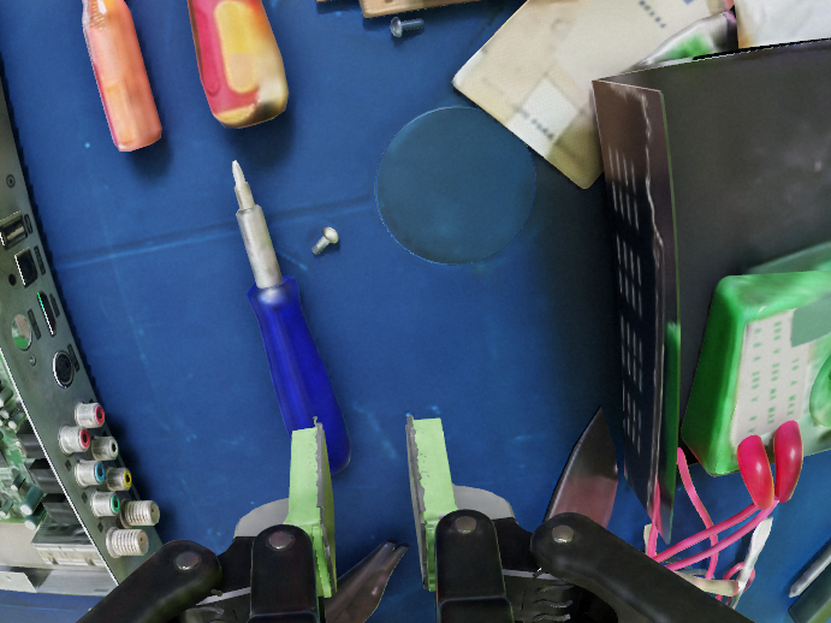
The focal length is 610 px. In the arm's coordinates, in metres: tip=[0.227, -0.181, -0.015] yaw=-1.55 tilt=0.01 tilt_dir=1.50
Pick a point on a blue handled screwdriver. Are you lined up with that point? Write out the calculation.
Blue handled screwdriver: pixel (283, 338)
Spot straight below the gripper: (365, 367)
Error right in the image ≈ -0.024 m
Error up in the image ≈ 0.021 m
Image right, in the arm's axes = (cos(yaw), sin(yaw)) = (cos(-1.55), sin(-1.55)) = (0.021, -1.000)
Image up, in the arm's axes = (-sin(yaw), cos(yaw)) = (1.000, 0.021)
Move = error right · image right + error up · image up = -0.024 · (0.021, -1.000) + 0.021 · (1.000, 0.021) = (0.020, 0.024) m
Goal = tip + move = (0.227, -0.181) + (0.020, 0.024) = (0.247, -0.157) m
Length of the move = √(0.020² + 0.024²) = 0.031 m
Lined up (within 0.02 m)? 0.031 ≥ 0.02, so no
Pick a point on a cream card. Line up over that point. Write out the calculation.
Cream card: pixel (533, 73)
Spot straight below the gripper: (365, 367)
Error right in the image ≈ 0.055 m
Error up in the image ≈ 0.093 m
Image right, in the arm's axes = (cos(yaw), sin(yaw)) = (cos(-1.55), sin(-1.55)) = (0.021, -1.000)
Image up, in the arm's axes = (-sin(yaw), cos(yaw)) = (1.000, 0.021)
Move = error right · image right + error up · image up = 0.055 · (0.021, -1.000) + 0.093 · (1.000, 0.021) = (0.094, -0.053) m
Goal = tip + move = (0.227, -0.181) + (0.094, -0.053) = (0.321, -0.234) m
Length of the move = √(0.094² + (-0.053)²) = 0.108 m
Lined up to begin with (within 0.02 m)? 0.108 ≥ 0.02, so no
